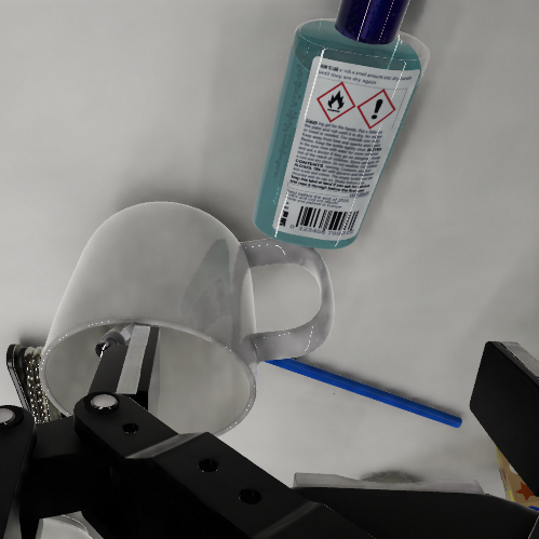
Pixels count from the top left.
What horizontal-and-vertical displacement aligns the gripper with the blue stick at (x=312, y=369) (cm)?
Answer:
right 4.0 and down 10.2
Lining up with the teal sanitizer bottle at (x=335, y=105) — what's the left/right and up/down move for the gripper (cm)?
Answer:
right 1.7 and up 6.0
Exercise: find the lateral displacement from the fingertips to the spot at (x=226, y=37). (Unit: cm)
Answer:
left 2.2
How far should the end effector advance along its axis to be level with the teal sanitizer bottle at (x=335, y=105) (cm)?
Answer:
7.9
